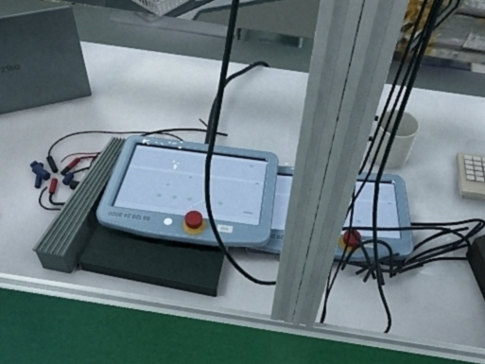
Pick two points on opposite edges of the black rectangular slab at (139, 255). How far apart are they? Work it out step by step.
Actual size ≈ 24.4 cm
Endpoints: (86, 245), (222, 273)
Apparent size = sqrt((222 - 86)^2 + (273 - 245)^2) = 139 px
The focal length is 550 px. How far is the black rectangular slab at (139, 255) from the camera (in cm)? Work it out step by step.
Distance from the camera = focal length * actual size / apparent size = 550 * 24.4 / 139 = 96.5 cm
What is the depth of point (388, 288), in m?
0.976
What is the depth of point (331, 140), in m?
0.397
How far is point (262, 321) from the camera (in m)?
0.619
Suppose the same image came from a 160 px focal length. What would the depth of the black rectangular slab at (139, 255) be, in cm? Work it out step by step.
Distance from the camera = focal length * actual size / apparent size = 160 * 24.4 / 139 = 28.1 cm
